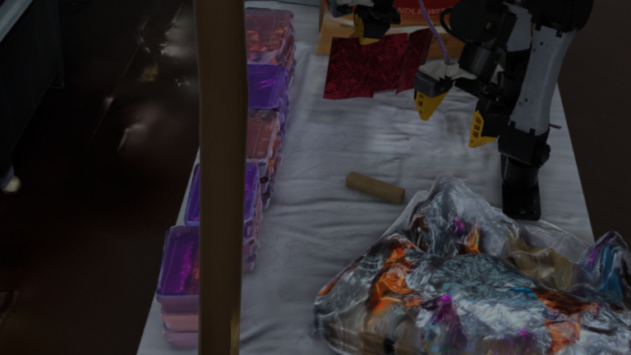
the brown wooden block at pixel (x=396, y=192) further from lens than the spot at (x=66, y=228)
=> no
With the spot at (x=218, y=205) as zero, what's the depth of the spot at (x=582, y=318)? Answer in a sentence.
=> The depth of the spot at (x=582, y=318) minus the depth of the spot at (x=218, y=205) comes out to 0.23 m.
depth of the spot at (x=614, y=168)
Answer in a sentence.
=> The image puts the spot at (x=614, y=168) at a depth of 2.85 m.
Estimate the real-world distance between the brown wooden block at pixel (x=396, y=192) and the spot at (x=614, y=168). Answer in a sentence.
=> The real-world distance between the brown wooden block at pixel (x=396, y=192) and the spot at (x=614, y=168) is approximately 1.46 m.
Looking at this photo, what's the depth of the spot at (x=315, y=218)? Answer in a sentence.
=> From where the picture was taken, the spot at (x=315, y=218) is about 1.64 m away.
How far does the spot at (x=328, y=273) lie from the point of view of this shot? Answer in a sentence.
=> The spot at (x=328, y=273) sits 1.52 m from the camera.
